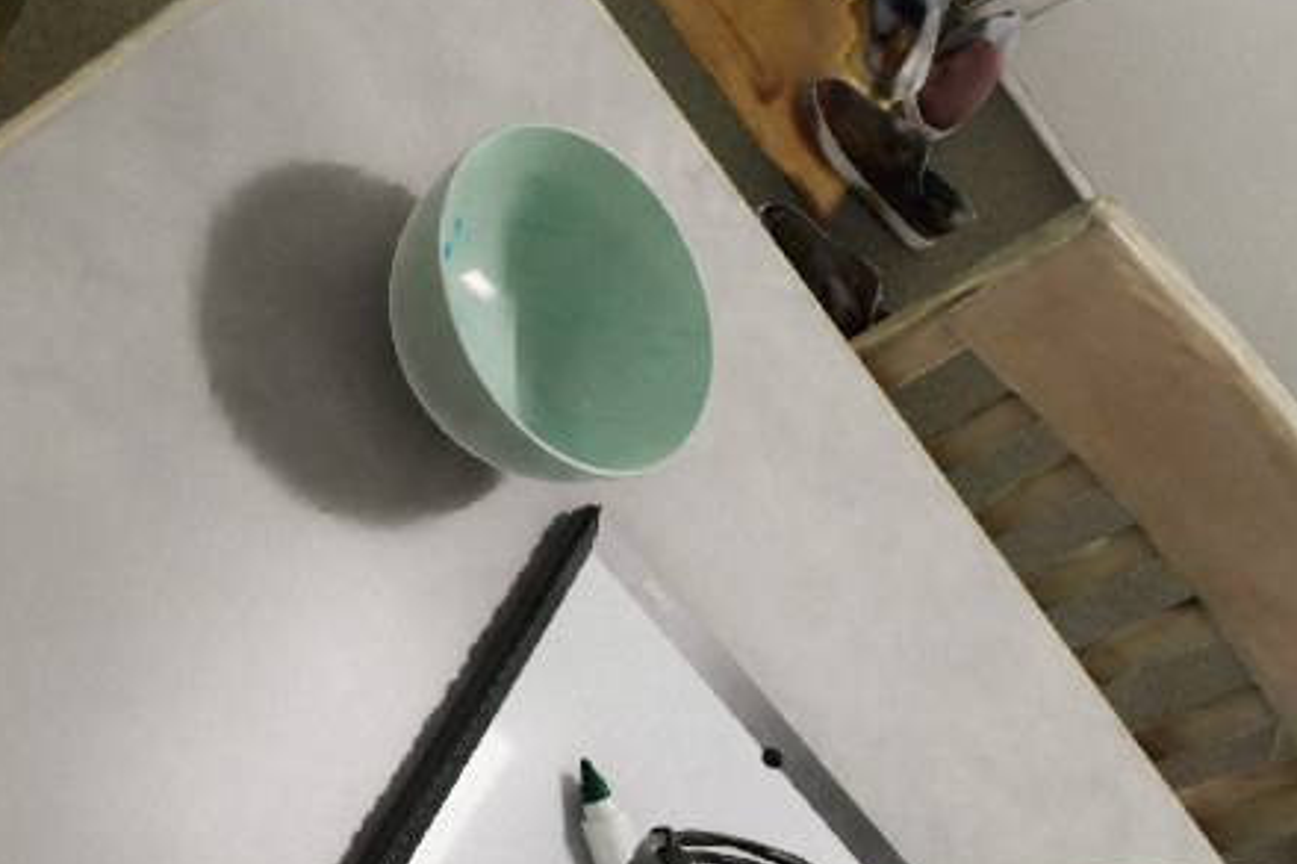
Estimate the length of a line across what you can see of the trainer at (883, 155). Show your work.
True size ~ 27.6 cm
Edges: (813, 82), (954, 230)
Size in the image = sqrt((954 - 813)**2 + (230 - 82)**2) = 204 px
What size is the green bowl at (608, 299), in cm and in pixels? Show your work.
True size ~ 15.1 cm
Edges: (552, 121), (552, 482)
Size in the image = 482 - 121 = 361 px
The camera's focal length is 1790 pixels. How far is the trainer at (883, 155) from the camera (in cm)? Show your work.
Distance from the camera = focal length * true size / size in the image = 1790 * 27.6 / 204 = 242.2 cm
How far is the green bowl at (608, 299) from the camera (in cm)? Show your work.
Distance from the camera = focal length * true size / size in the image = 1790 * 15.1 / 361 = 74.9 cm
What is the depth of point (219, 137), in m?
0.72
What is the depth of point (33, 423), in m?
0.62
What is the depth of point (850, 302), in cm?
216.2
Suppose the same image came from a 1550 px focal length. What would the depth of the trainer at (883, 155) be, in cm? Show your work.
Distance from the camera = focal length * true size / size in the image = 1550 * 27.6 / 204 = 209.7 cm
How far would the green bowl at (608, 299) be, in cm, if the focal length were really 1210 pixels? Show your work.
Distance from the camera = focal length * true size / size in the image = 1210 * 15.1 / 361 = 50.6 cm
